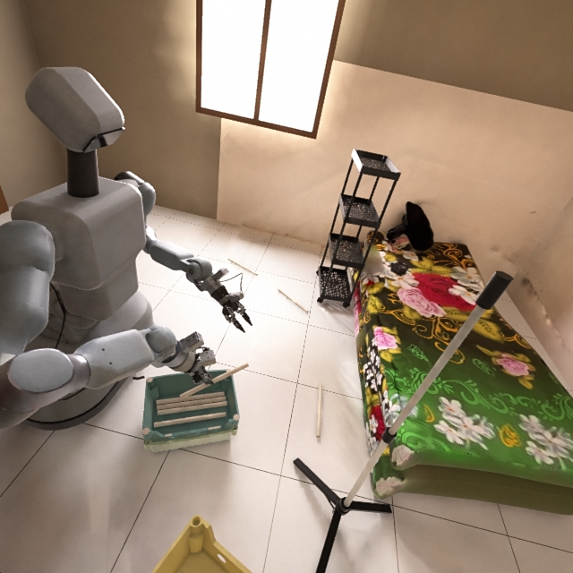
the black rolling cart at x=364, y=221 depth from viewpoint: 162.6 cm
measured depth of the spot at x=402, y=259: 209.5 cm
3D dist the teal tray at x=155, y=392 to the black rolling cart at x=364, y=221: 122.5 cm
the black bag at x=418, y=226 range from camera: 220.3 cm
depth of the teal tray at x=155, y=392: 118.5 cm
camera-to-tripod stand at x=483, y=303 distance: 52.0 cm
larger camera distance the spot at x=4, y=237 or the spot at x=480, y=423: The spot at x=480, y=423
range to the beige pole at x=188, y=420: 115.1 cm
